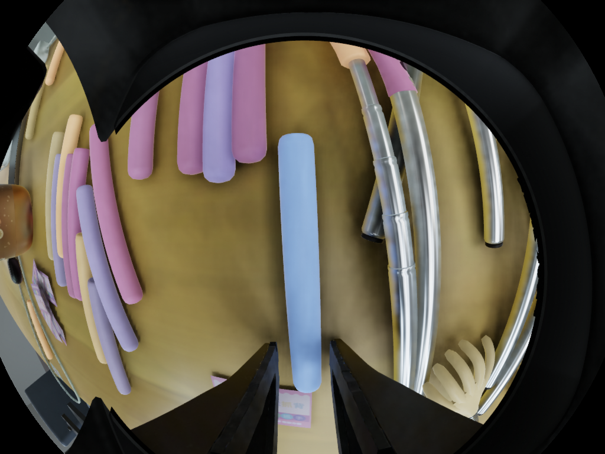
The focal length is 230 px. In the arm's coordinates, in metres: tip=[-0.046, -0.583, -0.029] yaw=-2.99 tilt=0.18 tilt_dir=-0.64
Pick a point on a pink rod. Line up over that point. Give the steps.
Pink rod: at (99, 152)
Going straight down, the gripper lands at: (304, 347)
Offset right in the picture ≈ -0.110 m
Offset up in the picture ≈ 0.101 m
Picture right, in the arm's axes = (cos(yaw), sin(yaw)) = (cos(-2.99), sin(-2.99)) = (-0.989, -0.151)
Picture up, in the arm's axes = (-sin(yaw), cos(yaw)) = (0.151, -0.989)
Move = offset right * picture right + offset up * picture up = -0.110 * (-0.989, -0.151) + 0.101 * (0.151, -0.989) = (0.124, -0.083) m
Target = tip + move = (-0.046, -0.583) + (0.124, -0.083) = (0.078, -0.666) m
Distance to move = sqrt(0.124^2 + (-0.083)^2) = 0.149 m
Lined up before the move (within 0.02 m)? 0.149 >= 0.02, so no
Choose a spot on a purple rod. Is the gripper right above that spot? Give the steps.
Purple rod: at (97, 250)
Going straight down, the gripper lands at: (304, 347)
Offset right in the picture ≈ -0.120 m
Offset up in the picture ≈ 0.046 m
Picture right, in the arm's axes = (cos(yaw), sin(yaw)) = (cos(-2.99), sin(-2.99)) = (-0.989, -0.151)
Picture up, in the arm's axes = (-sin(yaw), cos(yaw)) = (0.151, -0.989)
Move = offset right * picture right + offset up * picture up = -0.120 * (-0.989, -0.151) + 0.046 * (0.151, -0.989) = (0.126, -0.027) m
Target = tip + move = (-0.046, -0.583) + (0.126, -0.027) = (0.080, -0.610) m
Distance to move = sqrt(0.126^2 + (-0.027)^2) = 0.129 m
Lined up (within 0.02 m)? 0.129 >= 0.02, so no
